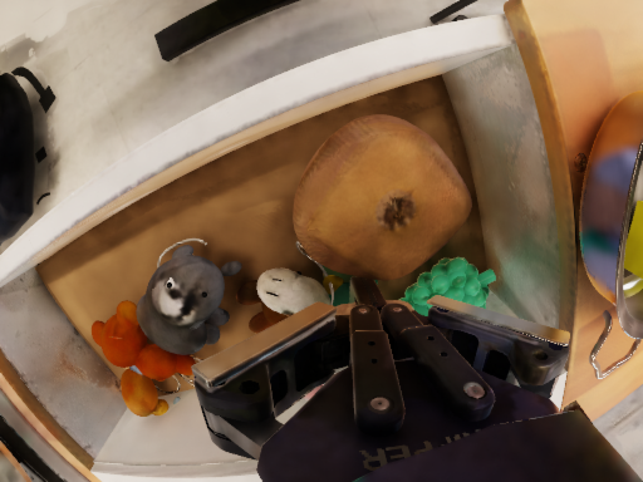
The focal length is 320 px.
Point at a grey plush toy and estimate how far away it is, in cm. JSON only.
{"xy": [183, 293], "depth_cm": 14.8}
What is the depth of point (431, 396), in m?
0.077
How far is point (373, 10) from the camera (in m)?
0.535
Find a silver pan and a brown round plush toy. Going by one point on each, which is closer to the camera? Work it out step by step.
Silver pan: at (598, 211), depth ≈ 7.4 cm
Brown round plush toy: at (358, 176), depth ≈ 11.5 cm
Compare the depths: 7.4 < 11.5
Closer to the camera: silver pan
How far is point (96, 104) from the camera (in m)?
0.581
